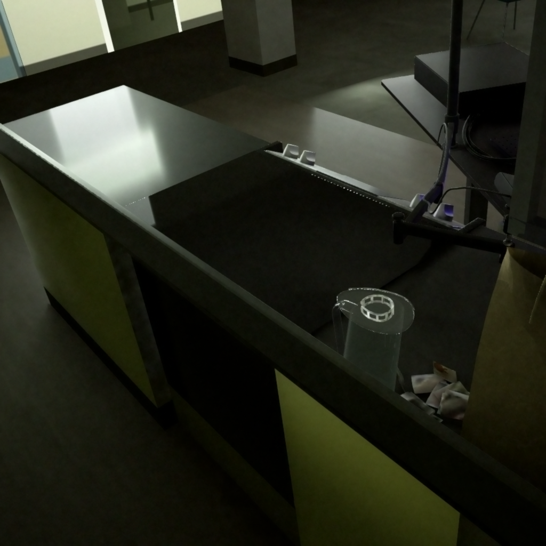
Is distance camera to the lidded container at (369, 312) smaller than 1.4 m? Answer yes or no. Answer: Yes
Is distance camera to the point at (35, 202) smaller than 5 m? Answer yes or no. Answer: Yes
Is distance camera to the point at (527, 283) smaller than 1 m? Answer yes or no. Answer: Yes
Is distance camera to the point at (43, 200) smaller than 4 m? Answer yes or no. Answer: Yes
Is distance camera to the point at (38, 197) smaller than 1 m? Answer yes or no. Answer: No
